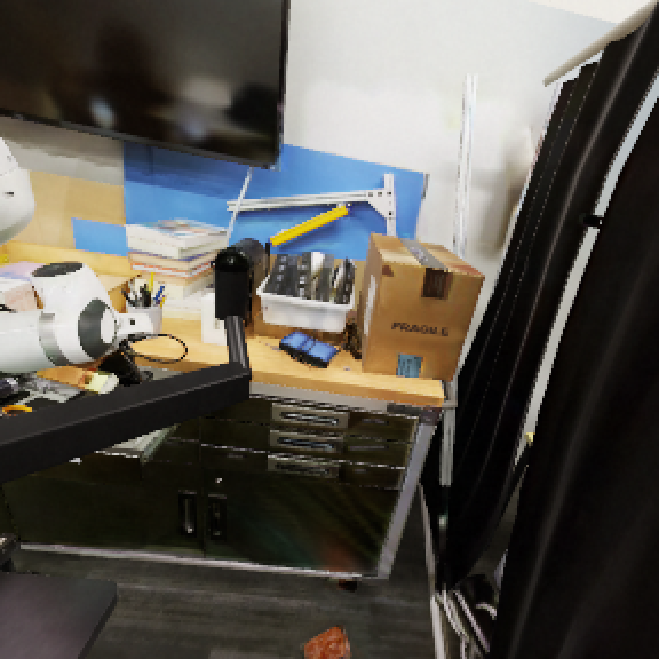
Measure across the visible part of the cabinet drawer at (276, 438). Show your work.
Physical size ≈ 57.4 cm
Endpoints: (199, 429), (409, 454)
Size in pixels = √((409 - 199)² + (454 - 429)²) = 211 px
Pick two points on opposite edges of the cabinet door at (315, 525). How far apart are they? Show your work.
Physical size ≈ 57.0 cm
Endpoints: (203, 513), (386, 533)
Size in pixels = √((386 - 203)² + (533 - 513)²) = 184 px
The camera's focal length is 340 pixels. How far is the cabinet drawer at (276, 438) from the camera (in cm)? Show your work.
Distance = focal length × physical size / size in pixels = 340 × 57.4 / 211 = 92.5 cm
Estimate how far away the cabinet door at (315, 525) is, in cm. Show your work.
Distance = focal length × physical size / size in pixels = 340 × 57.0 / 184 = 105.3 cm
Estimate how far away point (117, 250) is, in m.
1.486
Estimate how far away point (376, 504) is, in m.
1.049
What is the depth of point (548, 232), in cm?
104.5
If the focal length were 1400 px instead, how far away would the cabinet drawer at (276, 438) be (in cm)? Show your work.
Distance = focal length × physical size / size in pixels = 1400 × 57.4 / 211 = 380.9 cm
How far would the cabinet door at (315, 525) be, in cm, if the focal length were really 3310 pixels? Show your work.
Distance = focal length × physical size / size in pixels = 3310 × 57.0 / 184 = 1025.4 cm
